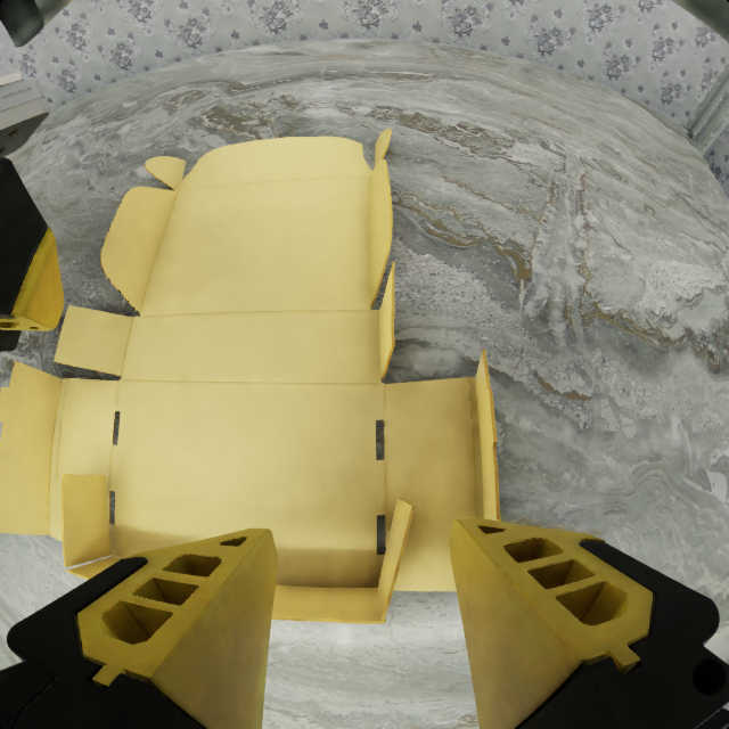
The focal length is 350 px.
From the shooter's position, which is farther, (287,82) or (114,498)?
(287,82)

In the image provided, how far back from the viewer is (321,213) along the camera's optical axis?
204 millimetres

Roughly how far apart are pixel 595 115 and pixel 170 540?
52.4cm

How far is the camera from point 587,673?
24 mm

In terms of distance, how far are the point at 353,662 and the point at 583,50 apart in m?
0.66

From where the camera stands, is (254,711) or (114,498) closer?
(254,711)

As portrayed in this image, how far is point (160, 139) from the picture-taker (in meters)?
0.24

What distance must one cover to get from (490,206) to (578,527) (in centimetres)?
20.3

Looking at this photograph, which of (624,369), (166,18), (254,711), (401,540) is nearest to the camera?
(254,711)

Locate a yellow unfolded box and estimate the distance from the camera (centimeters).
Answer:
[285, 337], 17.8 centimeters

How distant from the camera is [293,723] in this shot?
115mm

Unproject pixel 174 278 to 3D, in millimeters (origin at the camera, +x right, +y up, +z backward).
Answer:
(-114, 52, -189)

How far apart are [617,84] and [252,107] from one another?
20.04 inches

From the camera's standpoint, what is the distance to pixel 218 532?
0.482 feet

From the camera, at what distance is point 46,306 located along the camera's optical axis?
9.4 centimetres

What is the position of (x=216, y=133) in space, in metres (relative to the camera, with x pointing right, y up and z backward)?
(-0.124, 0.194, -0.236)

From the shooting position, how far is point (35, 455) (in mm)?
135

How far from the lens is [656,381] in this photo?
0.17 m
